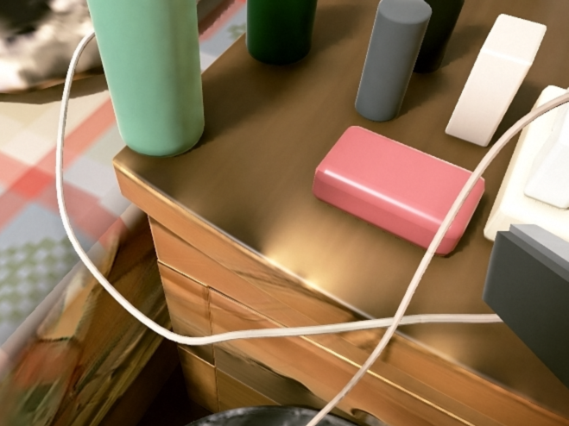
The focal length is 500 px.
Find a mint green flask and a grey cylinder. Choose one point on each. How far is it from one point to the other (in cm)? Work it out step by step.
Mint green flask: at (155, 100), depth ≈ 25.6 cm
Grey cylinder: at (390, 80), depth ≈ 28.3 cm
Difference in the image plane ≈ 13.0 cm
Depth difference = 28.3 - 25.6 = 2.7 cm
Total distance = sqrt(difference in the image plane^2 + depth difference^2) = sqrt(13.0^2 + 2.7^2) = 13.3 cm
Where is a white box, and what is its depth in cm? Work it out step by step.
Pixel: (493, 80)
Opposite edges: (472, 69), (517, 89)
Span in pixels = sqrt((517 - 472)^2 + (89 - 69)^2) = 49 px
Actual span ≈ 2.5 cm
Distance from the camera = focal length * actual span / span in pixels = 500 * 2.5 / 49 = 25.5 cm
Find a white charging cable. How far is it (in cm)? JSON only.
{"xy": [378, 322], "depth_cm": 22.2}
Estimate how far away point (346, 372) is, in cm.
32.9
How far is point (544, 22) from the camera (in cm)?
37.3
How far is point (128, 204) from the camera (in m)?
0.353
